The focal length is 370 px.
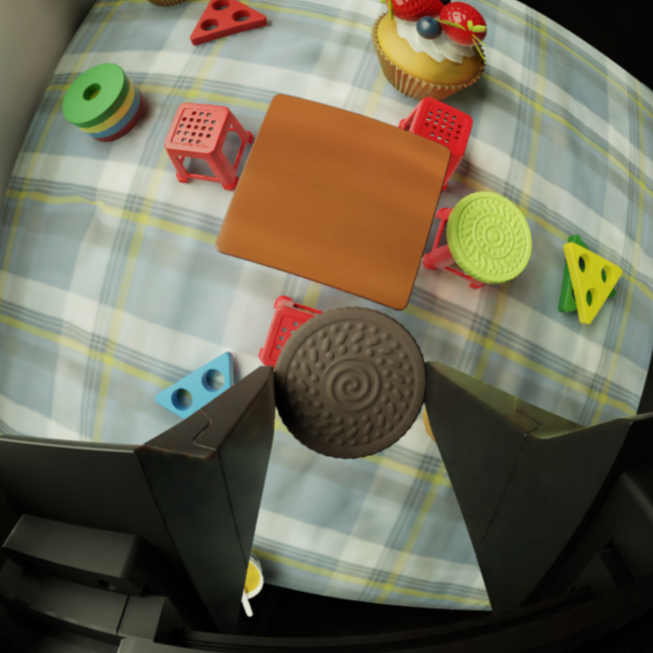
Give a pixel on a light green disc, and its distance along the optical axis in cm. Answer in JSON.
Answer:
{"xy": [486, 234], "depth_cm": 15.8}

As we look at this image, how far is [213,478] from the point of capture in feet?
0.176

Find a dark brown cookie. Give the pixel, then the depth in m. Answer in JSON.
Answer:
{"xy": [321, 394], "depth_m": 0.105}

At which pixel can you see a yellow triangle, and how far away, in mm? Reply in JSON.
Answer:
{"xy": [571, 249], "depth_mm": 192}

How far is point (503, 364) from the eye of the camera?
0.691 ft

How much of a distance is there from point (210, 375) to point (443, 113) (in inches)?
7.50

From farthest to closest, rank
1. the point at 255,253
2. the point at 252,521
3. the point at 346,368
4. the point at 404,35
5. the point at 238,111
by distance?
the point at 238,111 > the point at 404,35 > the point at 255,253 > the point at 346,368 > the point at 252,521

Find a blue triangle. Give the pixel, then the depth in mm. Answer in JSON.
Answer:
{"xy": [167, 399], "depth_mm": 192}

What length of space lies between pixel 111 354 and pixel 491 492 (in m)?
0.213

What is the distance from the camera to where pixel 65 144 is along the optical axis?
192 mm

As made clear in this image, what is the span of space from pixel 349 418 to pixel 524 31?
1.065 feet

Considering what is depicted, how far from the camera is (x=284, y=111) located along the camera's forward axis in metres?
0.129

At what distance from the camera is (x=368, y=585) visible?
0.697ft

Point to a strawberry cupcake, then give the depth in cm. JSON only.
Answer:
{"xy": [442, 43], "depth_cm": 15.1}

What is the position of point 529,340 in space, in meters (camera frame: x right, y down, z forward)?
(0.128, 0.007, 0.211)

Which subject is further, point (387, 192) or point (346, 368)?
point (387, 192)

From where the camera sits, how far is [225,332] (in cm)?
20.2

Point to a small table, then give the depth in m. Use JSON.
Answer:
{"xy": [362, 220], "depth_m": 0.131}

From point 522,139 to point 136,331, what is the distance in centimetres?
27.7

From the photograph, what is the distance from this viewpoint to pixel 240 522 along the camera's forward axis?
0.067 m

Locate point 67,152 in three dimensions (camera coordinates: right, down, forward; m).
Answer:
(-0.175, -0.126, 0.193)

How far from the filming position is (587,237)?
8.28 inches
